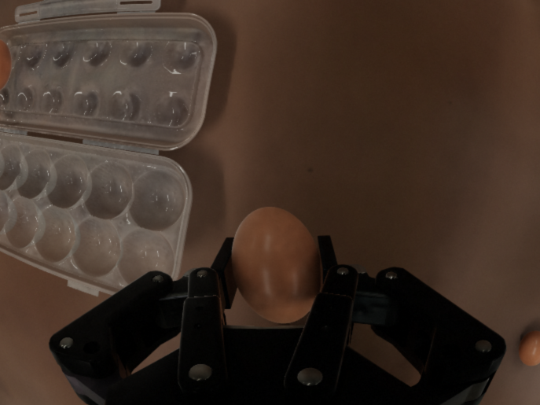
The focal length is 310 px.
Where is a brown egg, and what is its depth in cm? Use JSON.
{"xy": [280, 239], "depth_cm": 12.8}
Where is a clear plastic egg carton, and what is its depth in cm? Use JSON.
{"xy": [145, 64], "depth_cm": 22.8}
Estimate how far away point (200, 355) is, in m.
0.06
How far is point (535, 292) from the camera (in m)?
0.29
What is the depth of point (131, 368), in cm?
8.4
